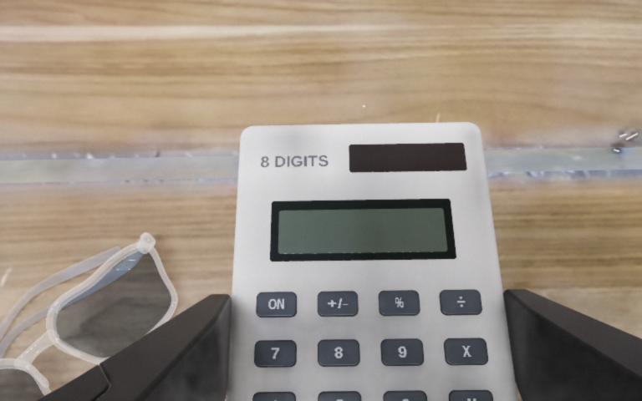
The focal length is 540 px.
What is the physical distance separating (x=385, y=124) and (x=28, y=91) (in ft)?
0.957

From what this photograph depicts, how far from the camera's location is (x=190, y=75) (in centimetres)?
33.5

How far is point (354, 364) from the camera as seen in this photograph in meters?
0.101

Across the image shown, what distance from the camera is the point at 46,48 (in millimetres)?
344

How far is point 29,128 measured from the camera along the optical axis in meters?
0.322

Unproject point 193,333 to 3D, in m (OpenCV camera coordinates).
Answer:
(-0.020, 0.021, 0.085)

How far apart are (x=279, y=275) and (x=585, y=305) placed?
0.751 ft

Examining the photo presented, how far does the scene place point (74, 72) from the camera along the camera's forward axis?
33.7cm

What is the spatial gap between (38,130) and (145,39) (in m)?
0.088

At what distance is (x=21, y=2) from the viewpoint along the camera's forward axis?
0.358 meters

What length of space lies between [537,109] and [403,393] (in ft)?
0.884

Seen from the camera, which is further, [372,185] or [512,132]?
[512,132]

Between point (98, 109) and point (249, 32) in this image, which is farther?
point (249, 32)

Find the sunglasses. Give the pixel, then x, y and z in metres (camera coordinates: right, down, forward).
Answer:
(87, 319), at (-0.112, 0.057, 0.256)

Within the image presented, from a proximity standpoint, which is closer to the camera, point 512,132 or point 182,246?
point 182,246

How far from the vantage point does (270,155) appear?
0.119 metres

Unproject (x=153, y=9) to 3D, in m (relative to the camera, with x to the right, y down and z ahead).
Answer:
(-0.111, -0.127, 0.355)

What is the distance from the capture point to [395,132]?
0.121 meters
